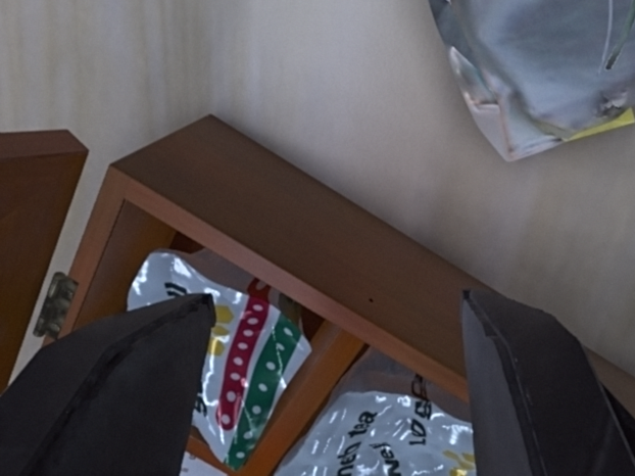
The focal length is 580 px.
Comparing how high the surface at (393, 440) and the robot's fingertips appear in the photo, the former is lower.
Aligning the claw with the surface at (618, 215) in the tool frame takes 7 centimetres right and 2 centimetres down.
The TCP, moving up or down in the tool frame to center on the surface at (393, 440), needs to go 7 centimetres down.
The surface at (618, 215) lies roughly 10 centimetres from the fingertips.
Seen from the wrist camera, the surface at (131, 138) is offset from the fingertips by 7 centimetres left.
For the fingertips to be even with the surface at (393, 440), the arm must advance 4 centimetres.
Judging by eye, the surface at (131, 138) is 18 centimetres from the camera.
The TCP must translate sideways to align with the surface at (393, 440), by 1 centimetre right.
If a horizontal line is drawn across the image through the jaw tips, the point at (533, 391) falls below it.
